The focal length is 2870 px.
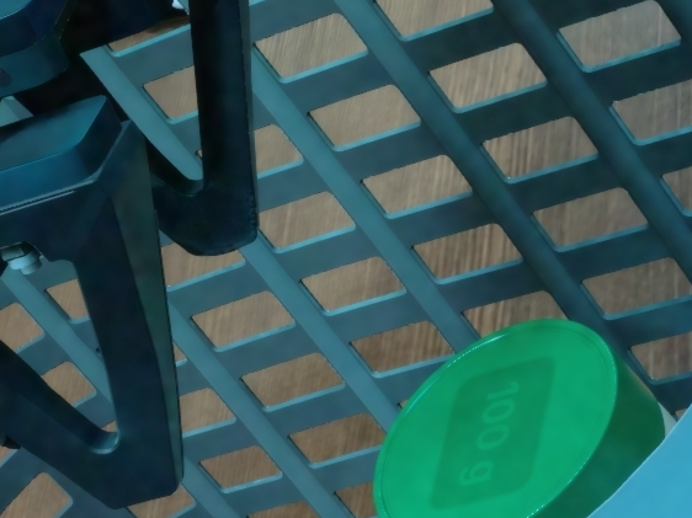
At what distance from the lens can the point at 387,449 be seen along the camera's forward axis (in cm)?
67.7

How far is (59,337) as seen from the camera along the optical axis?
0.759 metres

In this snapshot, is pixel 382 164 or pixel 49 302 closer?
pixel 382 164

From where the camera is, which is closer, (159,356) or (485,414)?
(159,356)

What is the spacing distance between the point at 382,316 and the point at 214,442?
0.076m

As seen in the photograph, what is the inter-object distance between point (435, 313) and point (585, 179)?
66 millimetres

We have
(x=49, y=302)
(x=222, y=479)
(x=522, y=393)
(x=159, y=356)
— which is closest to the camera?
(x=159, y=356)

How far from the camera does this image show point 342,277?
963 mm

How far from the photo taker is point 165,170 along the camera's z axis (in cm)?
57.9

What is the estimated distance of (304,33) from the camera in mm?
1099

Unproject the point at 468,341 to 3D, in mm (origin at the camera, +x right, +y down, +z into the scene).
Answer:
(30, 20, 713)

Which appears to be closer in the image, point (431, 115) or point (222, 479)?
point (431, 115)

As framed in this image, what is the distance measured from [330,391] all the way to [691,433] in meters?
0.408

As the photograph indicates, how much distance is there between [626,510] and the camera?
33.7cm

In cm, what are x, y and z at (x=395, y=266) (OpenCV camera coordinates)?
(1.2, 0.2, 70.4)

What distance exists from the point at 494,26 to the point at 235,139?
95 mm

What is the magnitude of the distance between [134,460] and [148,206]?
54mm

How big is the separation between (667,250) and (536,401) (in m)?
0.049

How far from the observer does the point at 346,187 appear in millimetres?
690

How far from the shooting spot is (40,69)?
1.512 ft

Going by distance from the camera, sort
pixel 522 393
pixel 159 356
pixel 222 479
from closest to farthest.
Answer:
pixel 159 356
pixel 522 393
pixel 222 479

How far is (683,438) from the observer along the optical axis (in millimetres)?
339

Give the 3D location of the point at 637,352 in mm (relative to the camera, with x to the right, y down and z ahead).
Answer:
(85, 27, 838)
